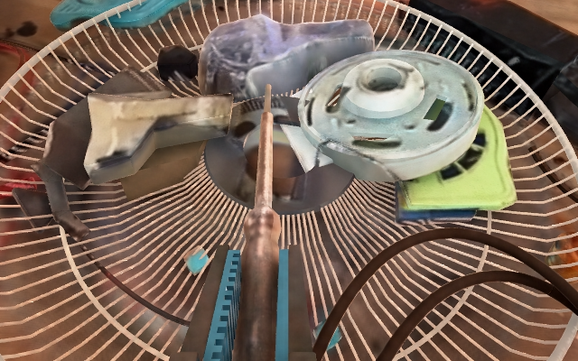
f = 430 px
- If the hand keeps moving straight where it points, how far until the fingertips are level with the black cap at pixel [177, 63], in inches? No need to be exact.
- Roughly 7 inches ahead of the tips.
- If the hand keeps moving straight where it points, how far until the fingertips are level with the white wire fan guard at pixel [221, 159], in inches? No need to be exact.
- Roughly 4 inches ahead of the tips.
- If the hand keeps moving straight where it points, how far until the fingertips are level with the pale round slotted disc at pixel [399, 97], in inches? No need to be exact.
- Roughly 5 inches ahead of the tips.
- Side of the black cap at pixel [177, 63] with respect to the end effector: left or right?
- Left, no doubt.
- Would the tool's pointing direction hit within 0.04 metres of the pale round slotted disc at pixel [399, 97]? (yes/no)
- no
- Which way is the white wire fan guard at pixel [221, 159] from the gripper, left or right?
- Left, judging by the image.
